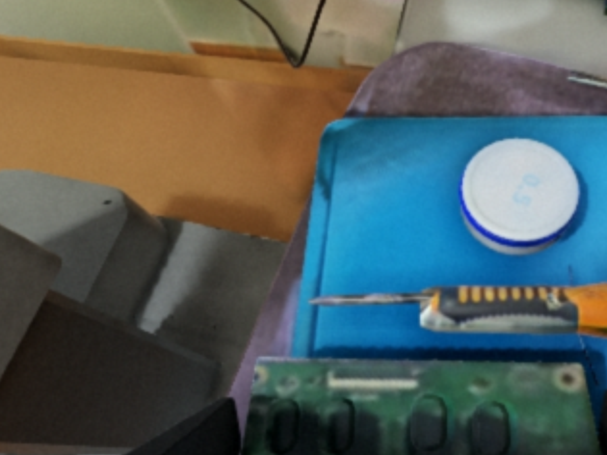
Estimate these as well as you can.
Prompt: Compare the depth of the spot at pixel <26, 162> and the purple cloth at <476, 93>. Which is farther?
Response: My answer is the spot at pixel <26, 162>.

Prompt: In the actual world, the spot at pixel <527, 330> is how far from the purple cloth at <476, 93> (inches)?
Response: Best guess: 3.4 inches.

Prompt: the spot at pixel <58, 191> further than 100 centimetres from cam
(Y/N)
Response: N

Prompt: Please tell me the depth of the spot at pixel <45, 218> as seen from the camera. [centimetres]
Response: 70.9 centimetres or so.

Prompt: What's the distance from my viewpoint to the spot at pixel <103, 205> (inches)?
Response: Maybe 28.8 inches.

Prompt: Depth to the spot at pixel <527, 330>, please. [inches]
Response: It's about 4.8 inches away.

